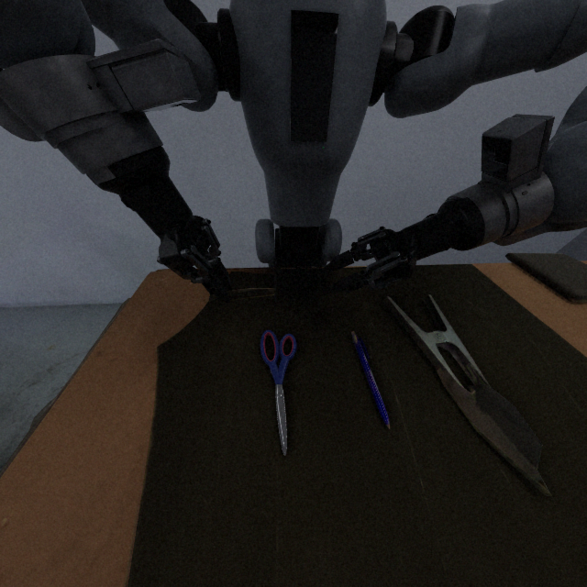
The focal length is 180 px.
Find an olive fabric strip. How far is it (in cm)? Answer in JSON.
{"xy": [238, 296], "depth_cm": 30.3}
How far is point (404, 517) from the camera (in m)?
0.199
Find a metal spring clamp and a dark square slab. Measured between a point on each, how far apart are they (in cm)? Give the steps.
Metal spring clamp: pixel (480, 407), depth ≈ 26.0 cm
Dark square slab: pixel (552, 267), depth ≈ 49.8 cm
Difference in the image plane ≈ 50.5 cm
Depth difference = 49.8 − 26.0 = 23.8 cm
Straight-line distance = √(difference in the image plane² + depth difference²) = √(50.5² + 23.8²) = 55.8 cm
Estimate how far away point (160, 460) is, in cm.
22.5
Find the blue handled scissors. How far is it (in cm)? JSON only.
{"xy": [282, 420], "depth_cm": 25.0}
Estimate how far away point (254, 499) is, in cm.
20.5
